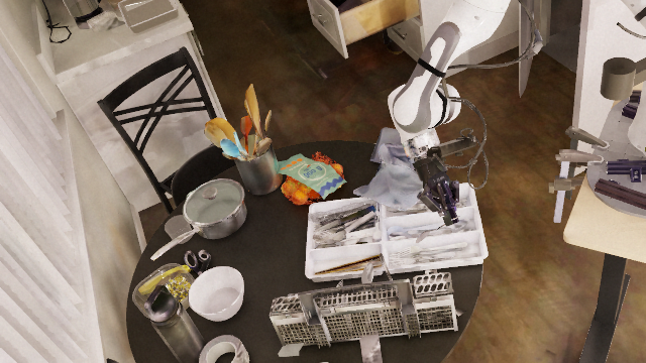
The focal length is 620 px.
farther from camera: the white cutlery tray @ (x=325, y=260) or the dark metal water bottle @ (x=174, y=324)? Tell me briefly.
The white cutlery tray is more distant.
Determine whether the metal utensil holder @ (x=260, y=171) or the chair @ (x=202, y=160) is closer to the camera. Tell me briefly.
It looks like the metal utensil holder is nearer.
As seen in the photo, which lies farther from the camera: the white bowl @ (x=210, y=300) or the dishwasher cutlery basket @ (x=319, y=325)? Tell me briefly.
The white bowl is further.
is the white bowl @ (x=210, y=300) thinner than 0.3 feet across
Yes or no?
no
